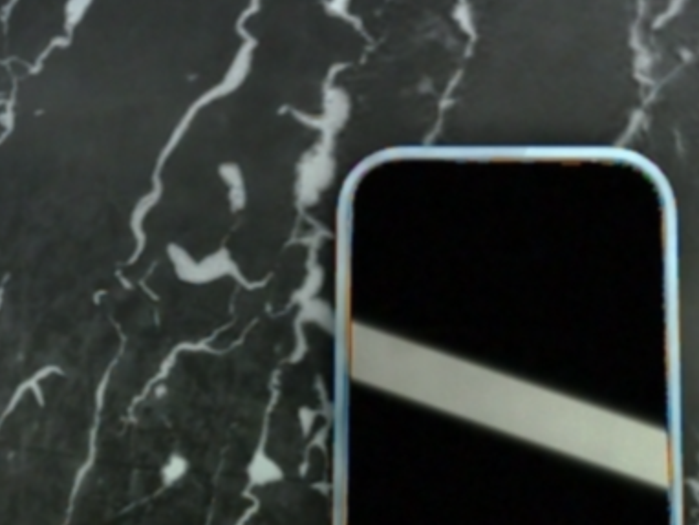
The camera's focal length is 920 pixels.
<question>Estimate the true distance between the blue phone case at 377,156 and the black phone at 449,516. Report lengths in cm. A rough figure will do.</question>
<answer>roughly 8 centimetres</answer>
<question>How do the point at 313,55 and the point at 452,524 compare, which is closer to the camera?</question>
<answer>the point at 452,524</answer>
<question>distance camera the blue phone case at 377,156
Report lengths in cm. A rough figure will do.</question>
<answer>roughly 21 centimetres</answer>
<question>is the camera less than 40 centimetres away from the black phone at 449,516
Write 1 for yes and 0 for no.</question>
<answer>1</answer>
